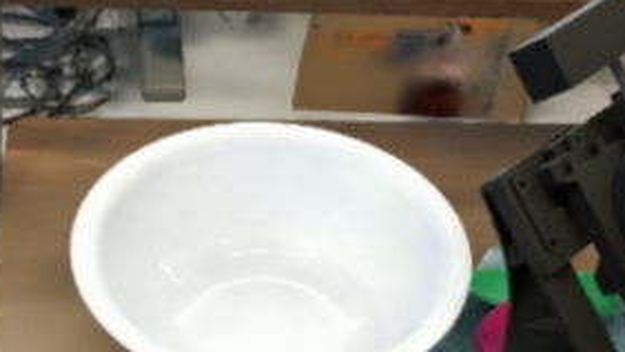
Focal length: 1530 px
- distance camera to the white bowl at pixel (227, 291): 86cm
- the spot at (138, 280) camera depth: 84cm
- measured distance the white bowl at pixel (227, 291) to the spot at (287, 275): 4cm
